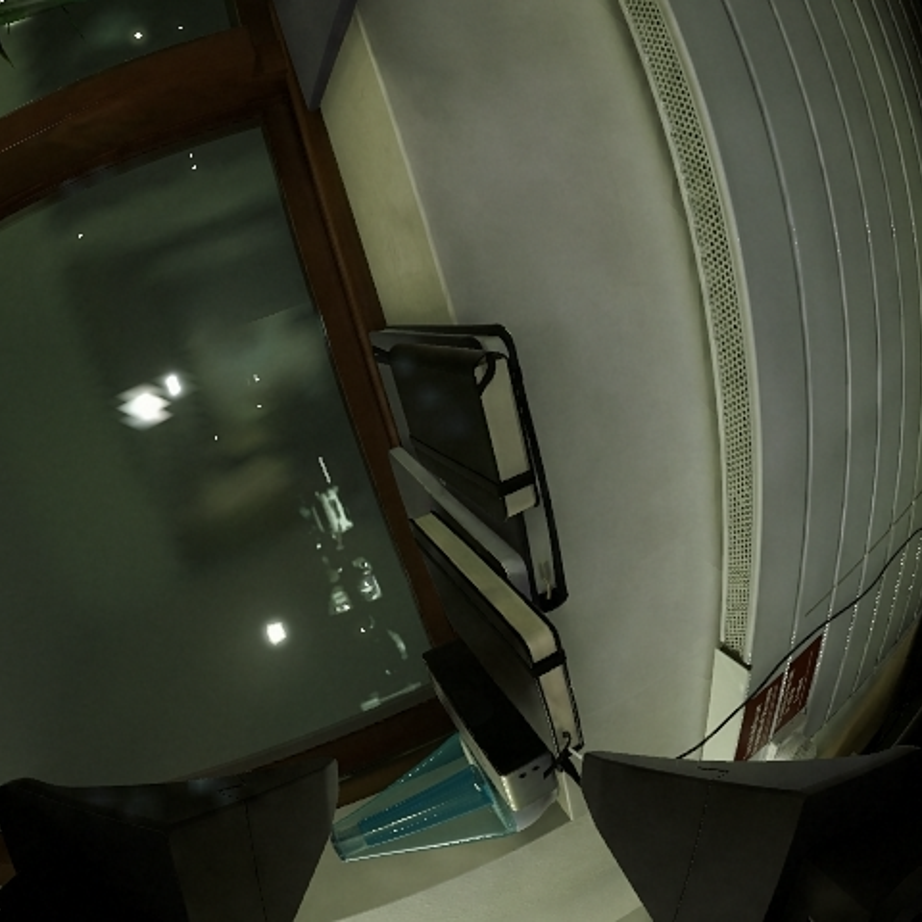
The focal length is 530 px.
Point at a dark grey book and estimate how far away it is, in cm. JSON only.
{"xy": [325, 27], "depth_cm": 22.6}
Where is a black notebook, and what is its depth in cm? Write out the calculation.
Pixel: (463, 448)
Edges: (437, 345), (508, 518)
Apparent span = sqrt((508 - 437)^2 + (518 - 345)^2) = 187 px
Real span: about 7.7 cm
Depth = focal length * real span / apparent span = 530 * 7.7 / 187 = 21.8 cm
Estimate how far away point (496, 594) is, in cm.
23.4
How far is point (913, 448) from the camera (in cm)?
42.8
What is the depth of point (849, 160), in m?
0.29
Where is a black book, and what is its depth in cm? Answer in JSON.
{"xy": [527, 654], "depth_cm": 19.9}
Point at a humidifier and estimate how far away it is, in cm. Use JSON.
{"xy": [440, 788], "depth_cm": 41.5}
